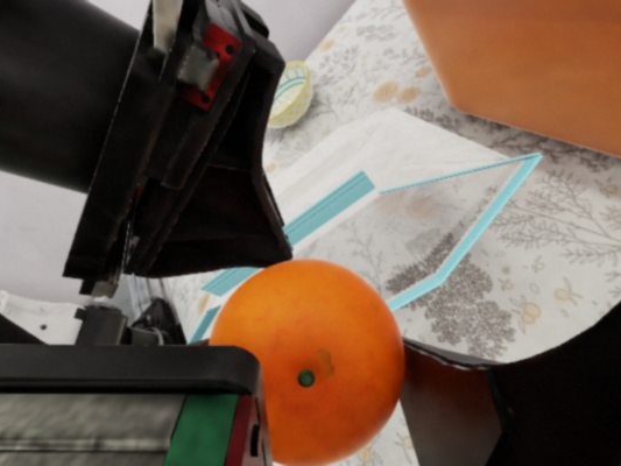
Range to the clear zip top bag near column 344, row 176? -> Roughly 0.249 metres
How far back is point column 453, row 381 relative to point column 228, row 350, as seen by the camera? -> Roughly 0.056 metres
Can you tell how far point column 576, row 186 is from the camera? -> Roughly 0.275 metres
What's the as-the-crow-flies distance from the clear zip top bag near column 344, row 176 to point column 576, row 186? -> Roughly 0.204 metres
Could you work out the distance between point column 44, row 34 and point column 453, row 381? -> Roughly 0.133 metres
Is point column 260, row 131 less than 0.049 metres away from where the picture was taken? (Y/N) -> N
